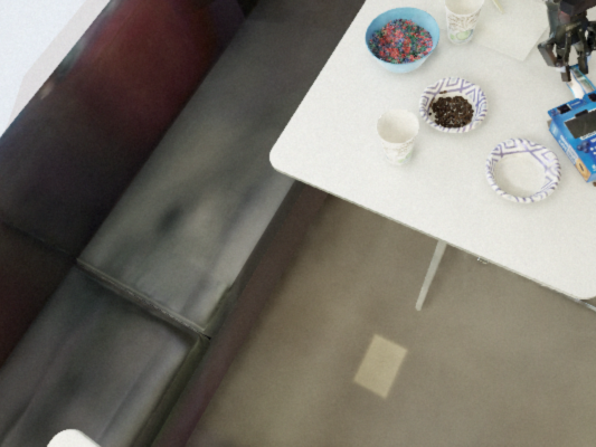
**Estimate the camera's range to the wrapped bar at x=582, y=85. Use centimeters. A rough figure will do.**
106cm

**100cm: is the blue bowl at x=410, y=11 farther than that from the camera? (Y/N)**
Y

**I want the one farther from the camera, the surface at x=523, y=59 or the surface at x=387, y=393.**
the surface at x=387, y=393

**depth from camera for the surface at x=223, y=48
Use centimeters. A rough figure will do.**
167cm

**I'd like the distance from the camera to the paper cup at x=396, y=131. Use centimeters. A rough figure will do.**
109cm

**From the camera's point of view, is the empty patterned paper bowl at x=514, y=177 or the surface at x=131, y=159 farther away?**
the surface at x=131, y=159

